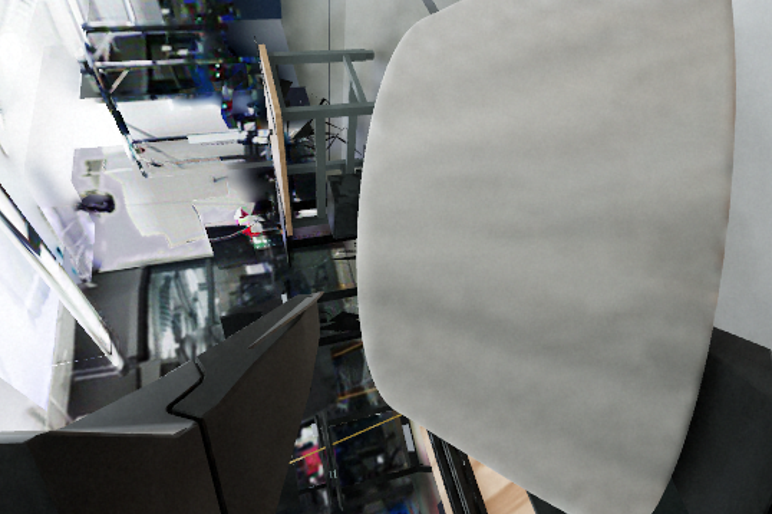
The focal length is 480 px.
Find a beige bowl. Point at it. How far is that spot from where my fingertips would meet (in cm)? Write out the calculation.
Where the fingertips would meet: at (461, 315), depth ≈ 11.1 cm
Beige bowl: at (497, 154), depth ≈ 8.9 cm
Ahead = object depth - fingertip depth = 8.9 - 11.1 = -2.2 cm
Right of the fingertips ≈ 0.4 cm
Down from the fingertips ≈ -3.2 cm
Straight-line distance = √(ahead² + right² + down²) = √((-2.2)² + 0.4² + (-3.2)²) = 3.9 cm
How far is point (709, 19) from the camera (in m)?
0.075
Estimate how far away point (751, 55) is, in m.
0.151
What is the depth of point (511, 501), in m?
0.469
